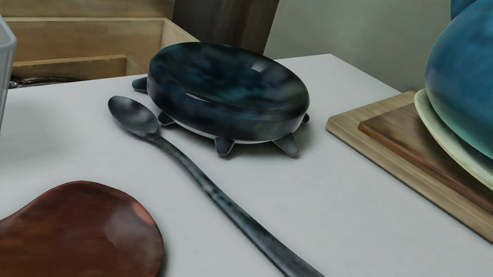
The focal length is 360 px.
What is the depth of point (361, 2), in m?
0.49
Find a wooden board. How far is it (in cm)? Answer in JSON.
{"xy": [451, 200], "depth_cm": 26.8}
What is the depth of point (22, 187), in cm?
19.2
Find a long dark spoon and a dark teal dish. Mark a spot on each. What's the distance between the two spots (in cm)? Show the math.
Long dark spoon: at (136, 118), depth ≈ 26.5 cm
Dark teal dish: at (249, 107), depth ≈ 27.4 cm
Offset across the image ≈ 8.3 cm
Depth offset = 27.4 - 26.5 = 0.9 cm
Total distance = sqrt(offset across the image^2 + depth offset^2) = sqrt(8.3^2 + 0.9^2) = 8.3 cm
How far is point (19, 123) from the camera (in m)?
0.23
